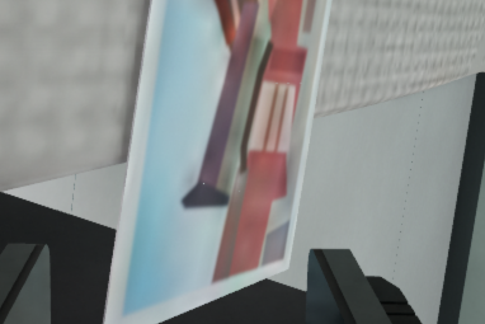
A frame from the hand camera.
### For the fingertips, which is closer: the spot at pixel x=309, y=76 or the postcard at x=205, y=178?
The postcard at x=205, y=178.

### How far across, left or right, is the spot at pixel x=253, y=210 from the jaws? Spell it out.
Right nineteen millimetres.

### How much more must the gripper move forward for its fingers to be level with the spot at pixel x=253, y=210? Spell it out.
Seventy-eight millimetres.

